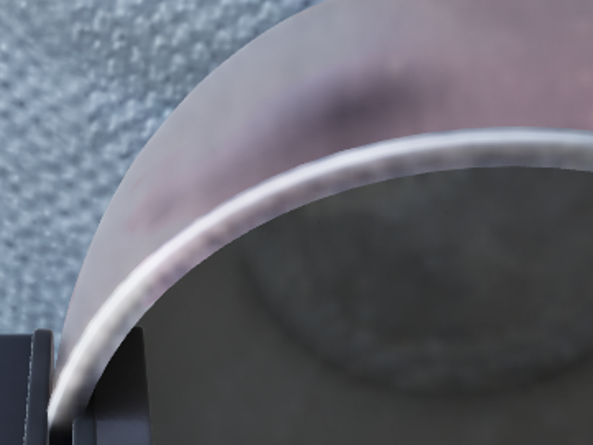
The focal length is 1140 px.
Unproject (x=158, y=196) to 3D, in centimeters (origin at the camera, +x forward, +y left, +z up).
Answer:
(10.9, 1.3, 0.3)

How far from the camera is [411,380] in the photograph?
0.207 m

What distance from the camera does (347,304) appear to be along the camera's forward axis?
0.204m

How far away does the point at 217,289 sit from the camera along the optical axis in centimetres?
19.1

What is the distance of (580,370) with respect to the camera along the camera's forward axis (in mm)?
203

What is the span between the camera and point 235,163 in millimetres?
102

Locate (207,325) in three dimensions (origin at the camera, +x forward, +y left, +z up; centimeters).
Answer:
(18.7, 1.5, -1.7)

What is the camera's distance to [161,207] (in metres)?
0.106

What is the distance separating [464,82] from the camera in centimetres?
10.1

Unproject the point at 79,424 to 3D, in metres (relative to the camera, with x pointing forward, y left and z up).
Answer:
(0.102, 0.020, -0.018)

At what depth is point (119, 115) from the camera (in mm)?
214

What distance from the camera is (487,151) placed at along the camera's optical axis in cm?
9.2
